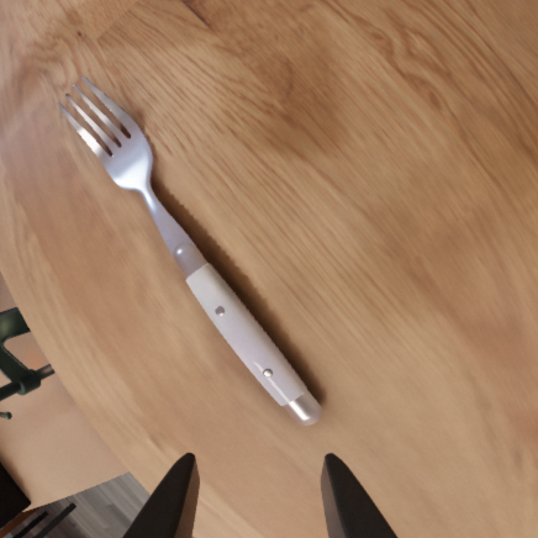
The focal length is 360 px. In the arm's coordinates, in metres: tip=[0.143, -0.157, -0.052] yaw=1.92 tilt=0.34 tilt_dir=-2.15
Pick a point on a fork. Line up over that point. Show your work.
Fork: at (124, 164)
Spot straight below the gripper: (284, 404)
Gap right in the image: about -0.082 m
Gap up in the image: about 0.108 m
Image right, in the arm's axes = (cos(yaw), sin(yaw)) = (cos(1.92), sin(1.92)) = (-0.342, 0.940)
Image up, in the arm's axes = (-sin(yaw), cos(yaw)) = (-0.940, -0.342)
Move = gap right * image right + gap up * image up = -0.082 * (-0.342, 0.940) + 0.108 * (-0.940, -0.342) = (-0.073, -0.114) m
Goal = tip + move = (0.143, -0.157) + (-0.073, -0.114) = (0.070, -0.271) m
Distance to move = sqrt((-0.073)^2 + (-0.114)^2) = 0.135 m
Lined up before the move (within 0.02 m)? 0.135 >= 0.02, so no
